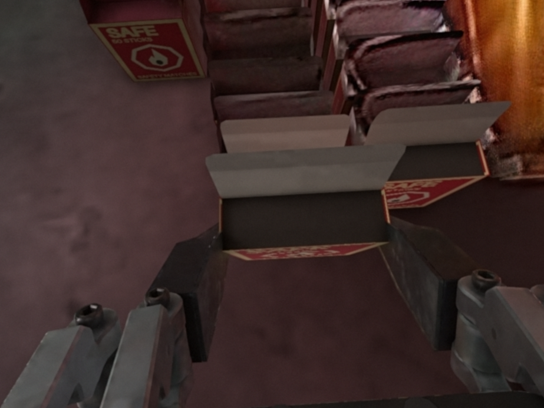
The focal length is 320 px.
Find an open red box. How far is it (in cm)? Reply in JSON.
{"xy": [317, 219], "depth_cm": 11.4}
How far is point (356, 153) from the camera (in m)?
0.091
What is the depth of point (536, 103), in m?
0.180
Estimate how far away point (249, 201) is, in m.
0.117
